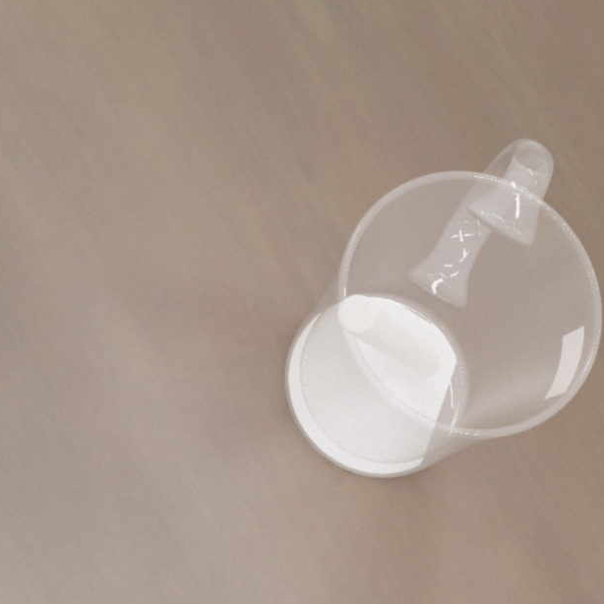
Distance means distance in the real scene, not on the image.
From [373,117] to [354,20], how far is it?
0.036m

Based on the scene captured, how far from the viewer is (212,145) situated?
3.308 ft

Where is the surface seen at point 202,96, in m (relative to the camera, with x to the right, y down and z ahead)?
(-0.034, -0.069, 1.012)

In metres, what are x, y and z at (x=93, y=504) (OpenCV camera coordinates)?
(-0.067, 0.065, 0.963)

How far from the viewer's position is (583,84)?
1052 millimetres

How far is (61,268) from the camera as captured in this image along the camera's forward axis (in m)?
0.982

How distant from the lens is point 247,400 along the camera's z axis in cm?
98.7

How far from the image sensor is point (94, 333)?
97.9 cm

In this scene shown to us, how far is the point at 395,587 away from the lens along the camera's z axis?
3.224ft

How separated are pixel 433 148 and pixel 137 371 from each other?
0.440 ft

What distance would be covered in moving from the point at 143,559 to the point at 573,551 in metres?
0.147

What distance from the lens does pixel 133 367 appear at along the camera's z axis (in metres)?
0.979

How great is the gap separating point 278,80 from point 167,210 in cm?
6.3

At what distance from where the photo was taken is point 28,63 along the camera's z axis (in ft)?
3.277
